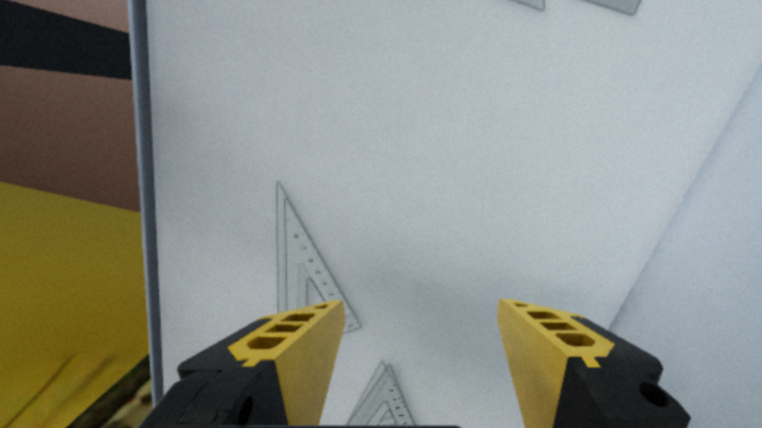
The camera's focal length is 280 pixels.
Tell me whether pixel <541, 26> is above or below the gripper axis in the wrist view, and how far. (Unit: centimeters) 14.1 cm up relative to the gripper axis.
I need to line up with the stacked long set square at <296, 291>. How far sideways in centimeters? Roughly 9.0 cm left.
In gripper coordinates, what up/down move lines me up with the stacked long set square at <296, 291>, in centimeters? It's 2.6 cm down in the gripper's frame.
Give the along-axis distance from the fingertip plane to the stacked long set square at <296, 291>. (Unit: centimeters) About 5.2 cm.
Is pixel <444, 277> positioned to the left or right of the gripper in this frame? My answer: right.
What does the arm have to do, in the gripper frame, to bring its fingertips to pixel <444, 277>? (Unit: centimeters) You'd move 1.6 cm right, 1.7 cm down and 5.7 cm forward.
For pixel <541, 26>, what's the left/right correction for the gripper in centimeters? Should be 6.6 cm right.
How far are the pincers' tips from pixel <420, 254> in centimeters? The fingertips are 5.7 cm from pixel <420, 254>.
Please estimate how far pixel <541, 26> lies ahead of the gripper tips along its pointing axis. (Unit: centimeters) Looks like 5.7 cm.
